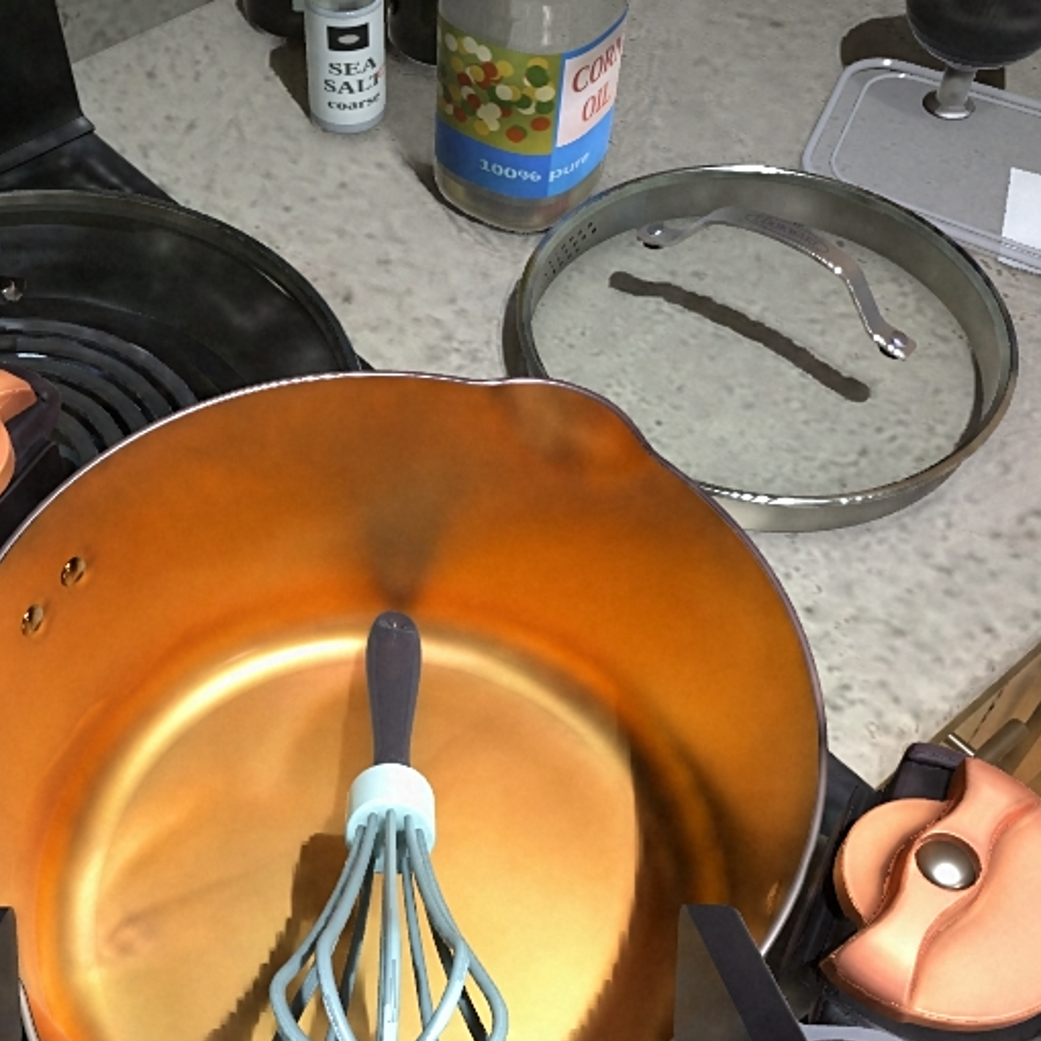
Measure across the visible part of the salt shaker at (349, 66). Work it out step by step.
Actual size ≈ 4.2 cm
Edges: (308, 68), (385, 65)
Size in the image = √((385 − 308)² + (68 − 65)²) = 77 px
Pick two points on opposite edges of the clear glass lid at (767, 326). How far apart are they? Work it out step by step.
Actual size ≈ 22.6 cm
Edges: (587, 198), (961, 464)
Size in the image = √((961 − 587)² + (464 − 198)²) = 459 px
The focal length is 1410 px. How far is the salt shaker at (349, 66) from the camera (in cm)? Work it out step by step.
Depth = focal length × actual size ÷ size in the image = 1410 × 4.2 ÷ 77 = 76.9 cm
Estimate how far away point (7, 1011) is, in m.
0.178
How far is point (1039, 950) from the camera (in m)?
0.291
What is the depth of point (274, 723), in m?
0.497
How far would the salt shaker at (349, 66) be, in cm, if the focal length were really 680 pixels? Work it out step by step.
Depth = focal length × actual size ÷ size in the image = 680 × 4.2 ÷ 77 = 37.1 cm
